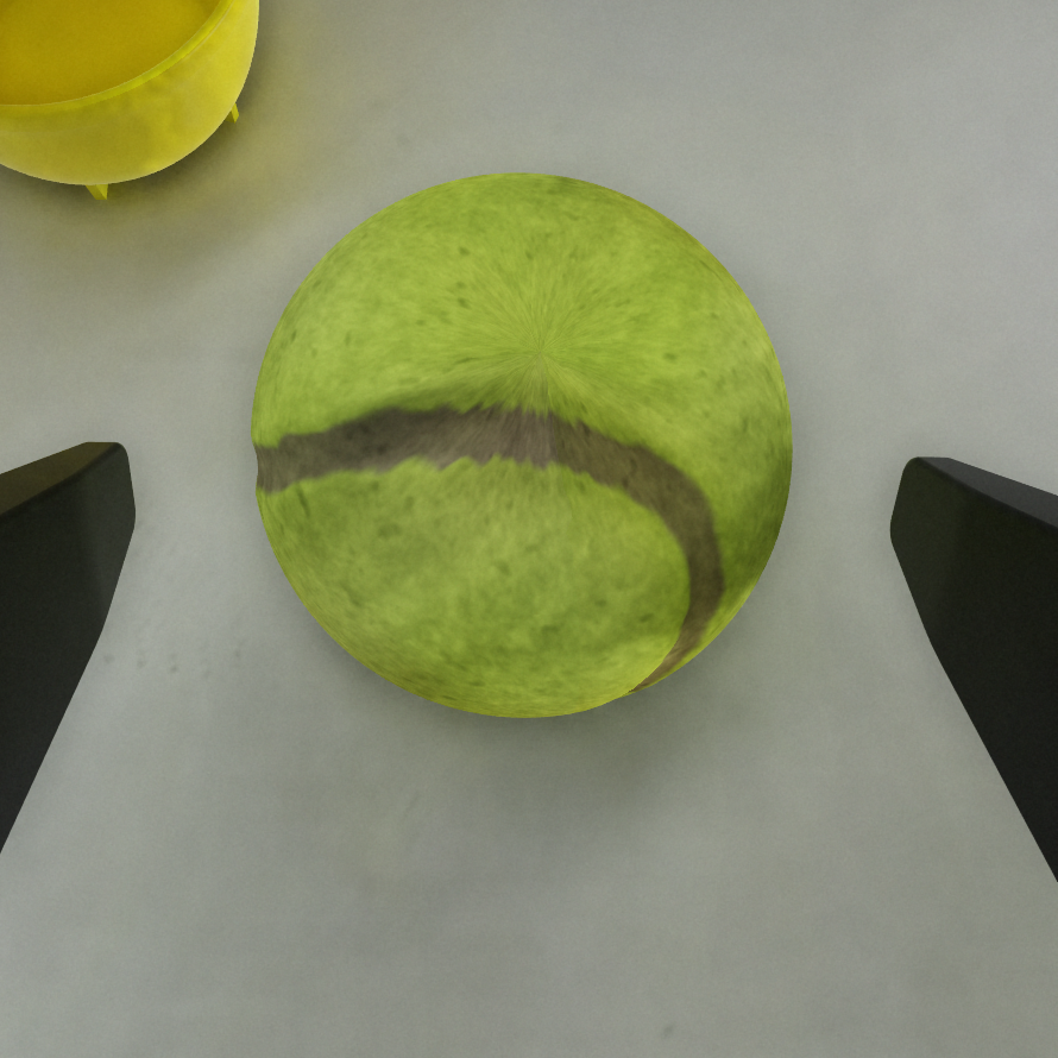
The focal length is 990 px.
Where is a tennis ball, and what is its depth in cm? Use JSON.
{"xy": [628, 470], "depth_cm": 9.0}
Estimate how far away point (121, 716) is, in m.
0.143
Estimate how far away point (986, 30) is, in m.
0.170
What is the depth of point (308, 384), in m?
0.098
